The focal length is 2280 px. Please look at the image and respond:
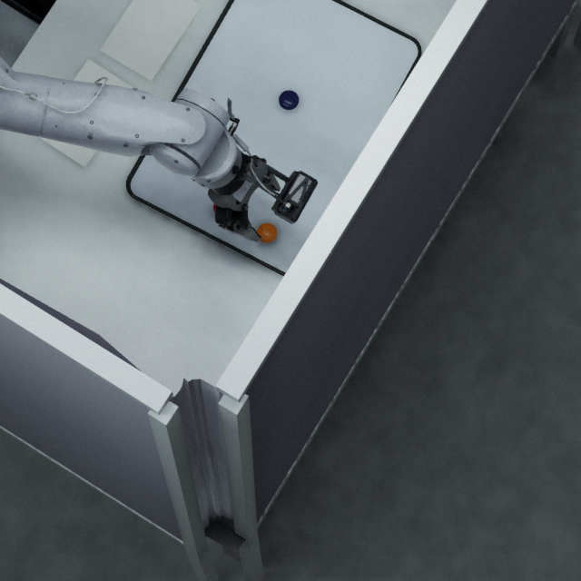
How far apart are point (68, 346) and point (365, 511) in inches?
67.07

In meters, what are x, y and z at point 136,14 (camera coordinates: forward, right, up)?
(3.443, -0.233, 0.418)

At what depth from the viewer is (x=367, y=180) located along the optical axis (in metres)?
2.42

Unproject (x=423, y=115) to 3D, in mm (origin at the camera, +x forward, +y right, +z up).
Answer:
(2531, 148, 194)

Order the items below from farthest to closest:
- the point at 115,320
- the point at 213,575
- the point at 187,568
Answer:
the point at 187,568 > the point at 213,575 > the point at 115,320

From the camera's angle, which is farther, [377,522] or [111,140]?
[377,522]

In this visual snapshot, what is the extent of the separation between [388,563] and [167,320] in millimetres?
863

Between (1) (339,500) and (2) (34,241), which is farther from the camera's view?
(1) (339,500)

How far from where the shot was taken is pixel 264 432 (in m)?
2.79

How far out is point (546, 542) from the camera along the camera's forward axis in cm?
400.3

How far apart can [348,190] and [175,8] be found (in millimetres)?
1097

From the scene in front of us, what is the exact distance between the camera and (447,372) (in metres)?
4.07

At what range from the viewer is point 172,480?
9.018 ft

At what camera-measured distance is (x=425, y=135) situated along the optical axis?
2651 mm

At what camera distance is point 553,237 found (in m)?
4.13

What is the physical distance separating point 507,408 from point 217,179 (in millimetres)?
1123

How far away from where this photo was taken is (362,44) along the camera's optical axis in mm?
3429
